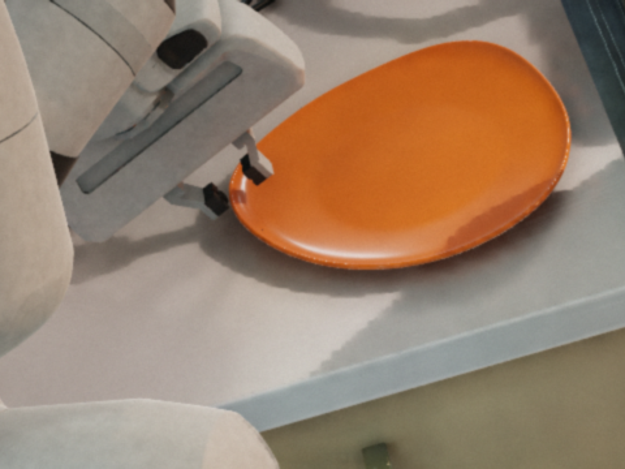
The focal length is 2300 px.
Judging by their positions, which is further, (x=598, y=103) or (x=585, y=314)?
(x=598, y=103)

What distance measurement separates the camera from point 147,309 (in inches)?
62.30

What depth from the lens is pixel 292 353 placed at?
1.506 meters

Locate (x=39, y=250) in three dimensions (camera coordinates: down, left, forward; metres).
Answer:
(0.007, 0.118, 0.996)

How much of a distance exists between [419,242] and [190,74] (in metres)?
0.190

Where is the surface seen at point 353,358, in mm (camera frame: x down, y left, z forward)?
(80, -26, 1486)

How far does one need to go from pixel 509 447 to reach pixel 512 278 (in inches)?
5.20

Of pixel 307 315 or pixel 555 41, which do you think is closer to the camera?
pixel 307 315

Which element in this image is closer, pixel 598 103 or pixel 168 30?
pixel 168 30

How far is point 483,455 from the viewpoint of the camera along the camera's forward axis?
156.9 centimetres

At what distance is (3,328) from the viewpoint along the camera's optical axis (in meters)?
0.990

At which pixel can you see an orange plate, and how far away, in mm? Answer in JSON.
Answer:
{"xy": [392, 130], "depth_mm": 1652}

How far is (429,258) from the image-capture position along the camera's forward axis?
4.967 feet

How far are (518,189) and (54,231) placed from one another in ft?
1.991

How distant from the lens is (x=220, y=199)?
1.618 m

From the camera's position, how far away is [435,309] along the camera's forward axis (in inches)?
59.13

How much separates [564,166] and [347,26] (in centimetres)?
29.7

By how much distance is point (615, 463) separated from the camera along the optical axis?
1.589 meters
